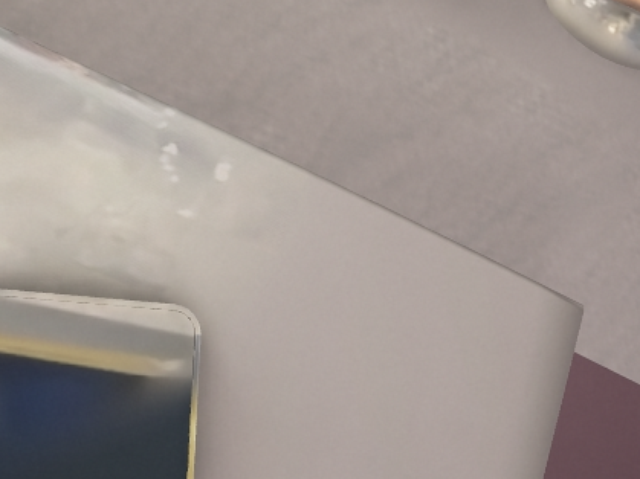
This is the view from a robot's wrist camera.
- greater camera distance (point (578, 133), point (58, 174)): Point (578, 133)
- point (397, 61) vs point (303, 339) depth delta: 86.8 centimeters
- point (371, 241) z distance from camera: 35.9 centimeters
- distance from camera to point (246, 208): 33.9 centimeters
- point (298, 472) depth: 32.6 centimeters
